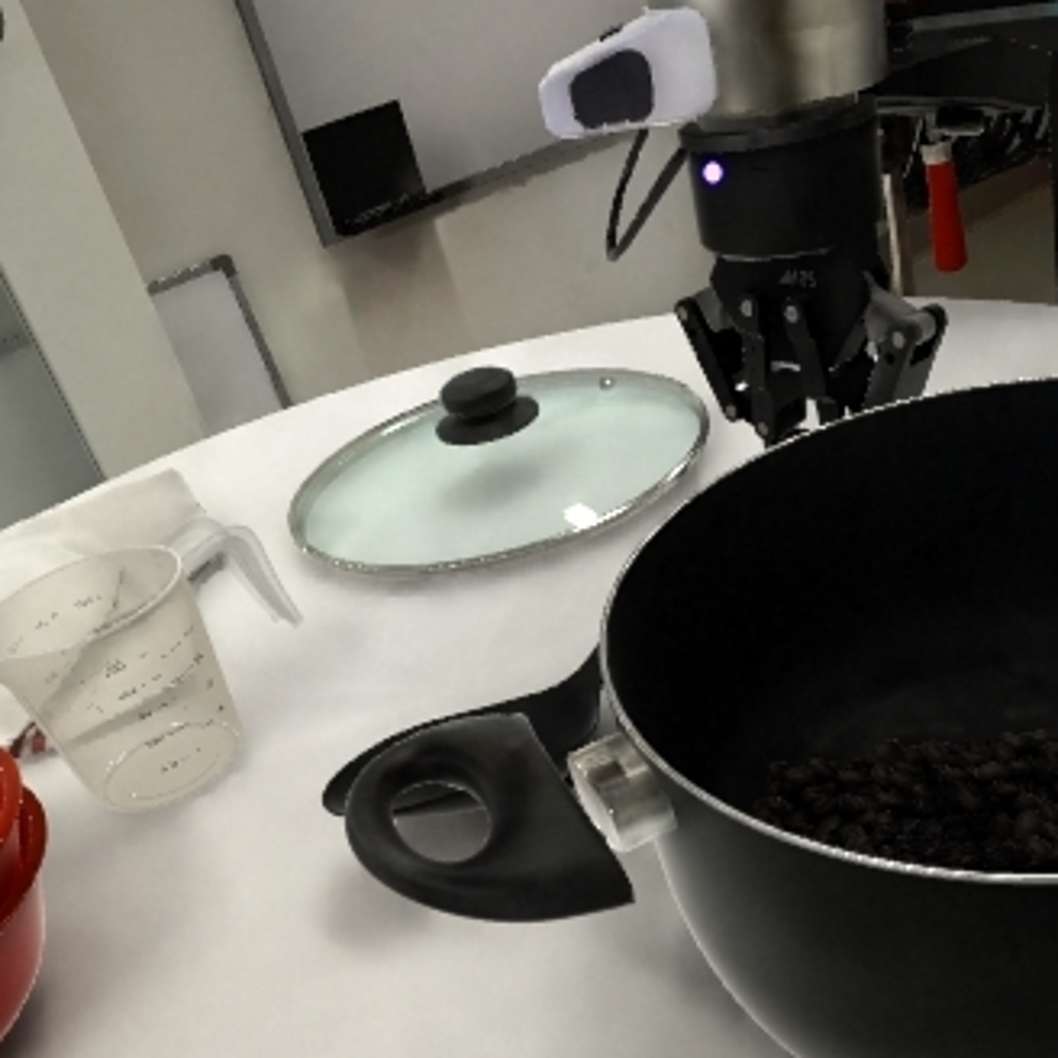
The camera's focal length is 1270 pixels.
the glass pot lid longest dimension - 9.7 in
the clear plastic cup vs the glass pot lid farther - the glass pot lid
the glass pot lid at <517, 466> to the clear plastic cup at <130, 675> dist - 9.8 in
